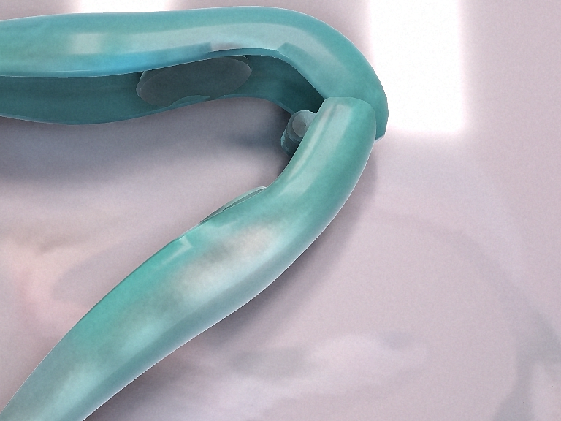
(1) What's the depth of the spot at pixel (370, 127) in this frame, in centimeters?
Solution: 27.1 cm
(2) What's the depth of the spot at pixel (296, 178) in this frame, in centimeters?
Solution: 26.0 cm
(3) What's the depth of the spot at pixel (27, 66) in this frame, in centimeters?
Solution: 25.2 cm
